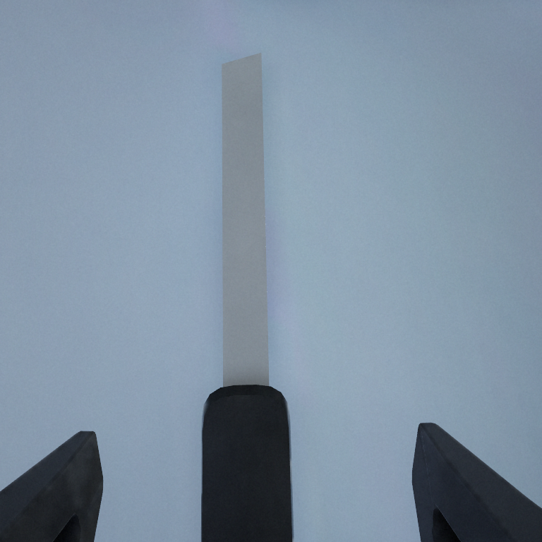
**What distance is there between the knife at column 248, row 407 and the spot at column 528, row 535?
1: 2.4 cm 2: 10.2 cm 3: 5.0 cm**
2

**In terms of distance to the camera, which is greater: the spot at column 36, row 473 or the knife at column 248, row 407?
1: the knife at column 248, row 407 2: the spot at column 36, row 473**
1

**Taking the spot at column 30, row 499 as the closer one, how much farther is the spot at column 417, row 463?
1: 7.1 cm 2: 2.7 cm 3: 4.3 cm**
2

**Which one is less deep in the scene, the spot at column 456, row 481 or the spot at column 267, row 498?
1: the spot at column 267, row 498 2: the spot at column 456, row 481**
2

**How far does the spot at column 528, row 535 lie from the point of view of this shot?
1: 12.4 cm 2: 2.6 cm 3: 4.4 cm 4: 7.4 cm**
4

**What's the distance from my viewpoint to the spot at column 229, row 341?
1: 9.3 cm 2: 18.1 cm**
2

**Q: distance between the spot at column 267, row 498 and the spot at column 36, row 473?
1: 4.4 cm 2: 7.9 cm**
2

